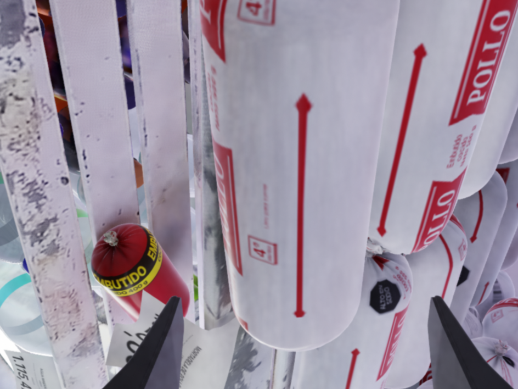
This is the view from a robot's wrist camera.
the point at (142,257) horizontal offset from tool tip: Left 6 inches
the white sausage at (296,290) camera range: 8 inches
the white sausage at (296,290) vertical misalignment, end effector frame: Down 1 inch
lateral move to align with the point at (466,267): Right 5 inches
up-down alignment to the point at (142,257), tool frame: Down 6 inches
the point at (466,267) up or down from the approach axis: Down
